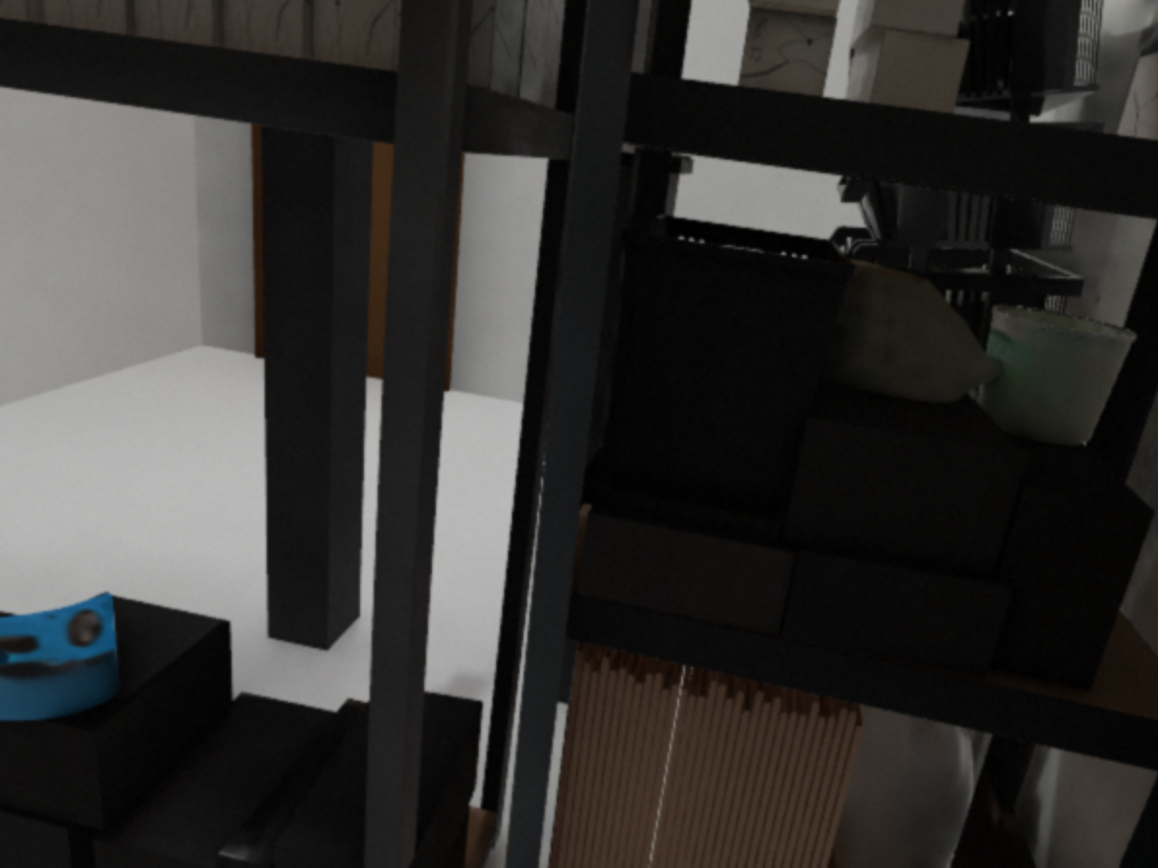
Tell me how wide the black basket near (682,427) is. Answer in a sentence.
Edge to edge, the black basket near (682,427) spans 173 mm.
Which of these is closer to the viewer: the black basket near (682,427) or the flat black box near (187,818)? Answer in a sentence.
When the black basket near (682,427) and the flat black box near (187,818) are compared by distance to the camera, the closer is the black basket.
Based on this photo, what's the distance between the black basket near (682,427) and the flat black box near (187,818)? Answer in a sentence.
Between the black basket near (682,427) and the flat black box near (187,818), the distance is 780 mm.
